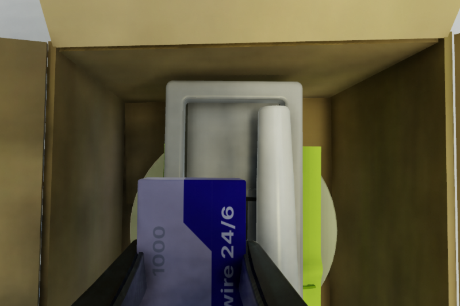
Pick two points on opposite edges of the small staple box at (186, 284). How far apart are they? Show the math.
True span: about 2.3 cm
Edge pixels: (146, 284), (239, 284)
Span in the image = 239 - 146 = 93 px
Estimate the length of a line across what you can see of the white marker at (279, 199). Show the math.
True span: about 1.4 cm
Edge pixels: (256, 200), (294, 199)
Span in the image = sqrt((294 - 256)^2 + (200 - 199)^2) = 38 px
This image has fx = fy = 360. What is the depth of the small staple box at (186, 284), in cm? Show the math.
Distance = focal length * true span / span in the image = 360 * 2.3 / 93 = 8.9 cm
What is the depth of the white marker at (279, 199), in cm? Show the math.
Distance = focal length * true span / span in the image = 360 * 1.4 / 38 = 13.3 cm
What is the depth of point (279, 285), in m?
0.07
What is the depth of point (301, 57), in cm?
13.5
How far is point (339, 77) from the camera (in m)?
0.17
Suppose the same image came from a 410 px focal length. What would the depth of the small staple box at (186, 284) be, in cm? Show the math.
Distance = focal length * true span / span in the image = 410 * 2.3 / 93 = 10.1 cm
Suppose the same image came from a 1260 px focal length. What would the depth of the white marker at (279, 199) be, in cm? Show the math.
Distance = focal length * true span / span in the image = 1260 * 1.4 / 38 = 46.4 cm
